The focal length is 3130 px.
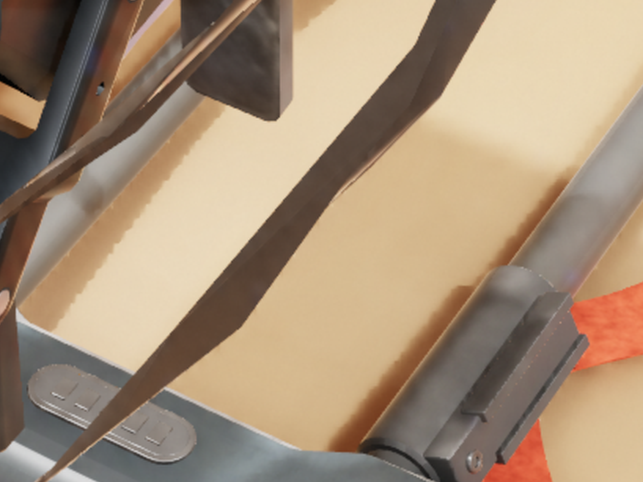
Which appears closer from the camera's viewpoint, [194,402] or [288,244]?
[288,244]

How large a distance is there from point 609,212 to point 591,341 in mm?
32

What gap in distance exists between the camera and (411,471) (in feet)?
2.036

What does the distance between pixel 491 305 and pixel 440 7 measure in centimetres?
37.4

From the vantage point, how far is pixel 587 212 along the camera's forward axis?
67.1cm

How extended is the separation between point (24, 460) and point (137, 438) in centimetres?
2.2

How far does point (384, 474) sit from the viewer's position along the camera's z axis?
0.609m

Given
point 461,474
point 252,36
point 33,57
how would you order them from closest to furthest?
point 33,57, point 252,36, point 461,474

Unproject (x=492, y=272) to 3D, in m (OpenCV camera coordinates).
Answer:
(0.036, 0.007, 0.659)

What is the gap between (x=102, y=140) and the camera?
0.312 meters

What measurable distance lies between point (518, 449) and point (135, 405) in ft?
1.021

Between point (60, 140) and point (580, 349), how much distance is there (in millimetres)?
188

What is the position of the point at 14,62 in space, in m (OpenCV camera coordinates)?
(-0.048, -0.028, 0.486)

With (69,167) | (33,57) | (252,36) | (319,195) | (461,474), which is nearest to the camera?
(319,195)

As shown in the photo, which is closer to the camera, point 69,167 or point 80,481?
point 69,167

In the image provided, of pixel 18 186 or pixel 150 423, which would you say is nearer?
pixel 18 186

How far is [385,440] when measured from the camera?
623mm

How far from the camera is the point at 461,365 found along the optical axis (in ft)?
2.087

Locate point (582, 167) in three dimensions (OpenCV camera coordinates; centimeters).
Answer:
(5.7, -1.6, 68.5)

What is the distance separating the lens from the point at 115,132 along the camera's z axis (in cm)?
31.4

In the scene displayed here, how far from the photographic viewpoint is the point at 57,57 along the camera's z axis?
1.630ft

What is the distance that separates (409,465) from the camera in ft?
2.038
